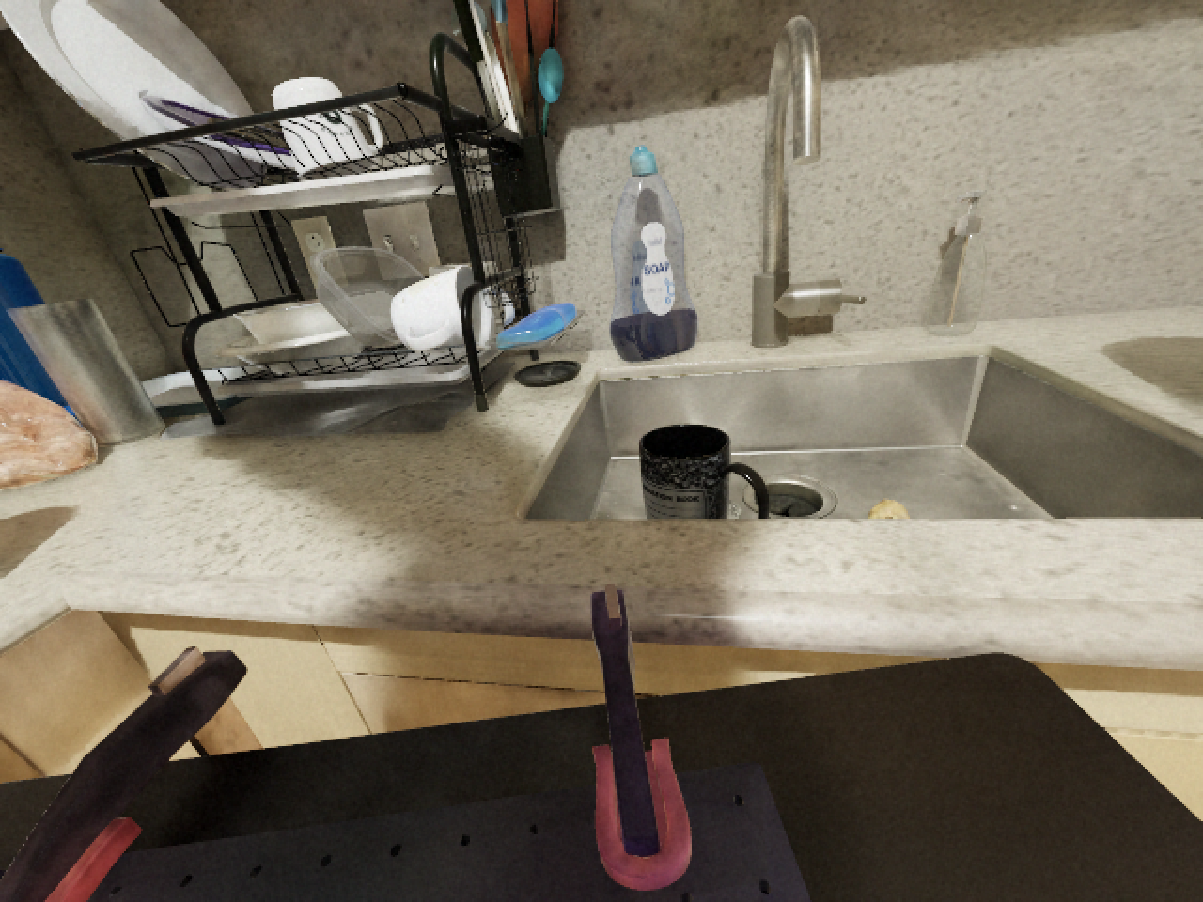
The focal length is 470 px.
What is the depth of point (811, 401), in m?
0.68
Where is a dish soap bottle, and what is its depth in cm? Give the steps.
Pixel: (651, 269)
Opposite edges: (612, 267), (683, 267)
Apparent size = 683 − 612 = 71 px
Actual size ≈ 10.4 cm
Depth = focal length × actual size / apparent size = 470 × 10.4 / 71 = 68.8 cm
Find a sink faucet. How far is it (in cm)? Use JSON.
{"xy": [807, 104], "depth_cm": 42.7}
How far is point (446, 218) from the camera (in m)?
0.76
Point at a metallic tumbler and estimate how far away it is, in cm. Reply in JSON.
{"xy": [111, 384], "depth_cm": 62.2}
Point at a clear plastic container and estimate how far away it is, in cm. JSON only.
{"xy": [356, 297], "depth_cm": 66.9}
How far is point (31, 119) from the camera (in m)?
0.78
